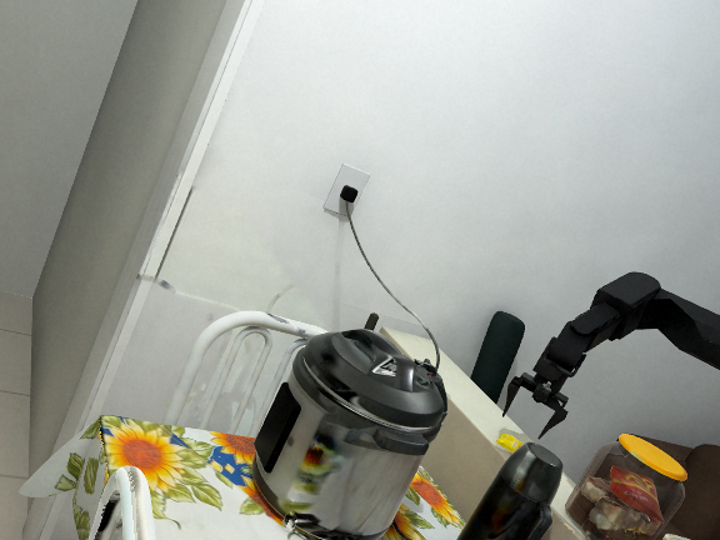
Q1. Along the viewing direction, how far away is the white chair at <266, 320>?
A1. 1391 millimetres

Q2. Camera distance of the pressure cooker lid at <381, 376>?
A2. 1099 millimetres

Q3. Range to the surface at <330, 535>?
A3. 1110 millimetres

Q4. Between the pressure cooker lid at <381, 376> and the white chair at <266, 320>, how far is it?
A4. 378 millimetres

